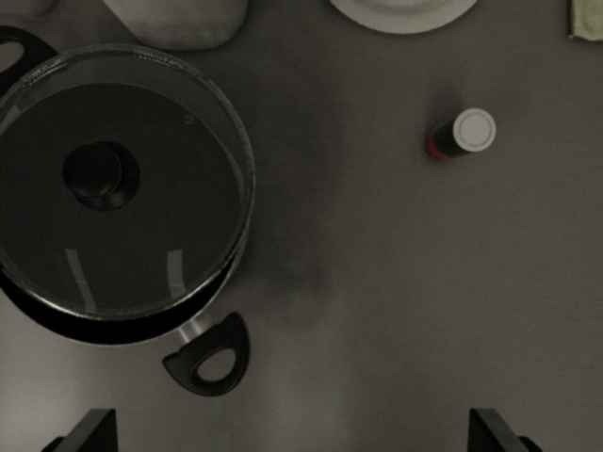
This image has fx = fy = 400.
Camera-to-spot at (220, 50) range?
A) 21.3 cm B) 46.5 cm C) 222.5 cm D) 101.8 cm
B
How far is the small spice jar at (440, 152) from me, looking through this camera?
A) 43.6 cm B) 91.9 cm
A
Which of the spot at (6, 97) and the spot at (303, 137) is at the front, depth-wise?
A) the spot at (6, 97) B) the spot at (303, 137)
A
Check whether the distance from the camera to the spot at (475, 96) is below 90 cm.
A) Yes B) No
A
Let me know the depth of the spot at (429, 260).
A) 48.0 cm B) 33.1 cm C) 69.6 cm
A
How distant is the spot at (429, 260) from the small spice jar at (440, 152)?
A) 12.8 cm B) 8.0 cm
A
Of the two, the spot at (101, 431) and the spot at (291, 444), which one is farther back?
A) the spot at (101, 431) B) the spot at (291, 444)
B
